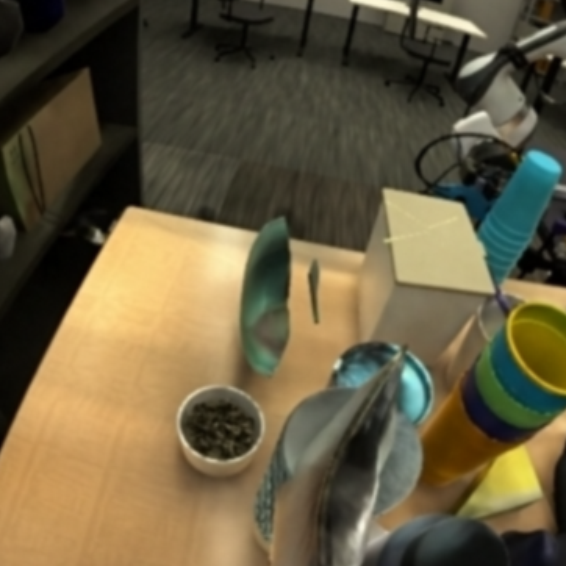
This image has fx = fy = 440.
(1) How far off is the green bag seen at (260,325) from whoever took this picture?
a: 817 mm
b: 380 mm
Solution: b
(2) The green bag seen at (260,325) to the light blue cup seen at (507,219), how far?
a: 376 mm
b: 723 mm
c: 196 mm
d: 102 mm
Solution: a
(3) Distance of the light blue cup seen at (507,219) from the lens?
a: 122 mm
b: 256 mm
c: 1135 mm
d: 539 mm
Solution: d
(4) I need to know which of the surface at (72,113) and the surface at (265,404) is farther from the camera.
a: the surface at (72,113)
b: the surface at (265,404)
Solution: a
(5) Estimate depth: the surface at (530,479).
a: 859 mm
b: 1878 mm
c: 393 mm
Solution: c
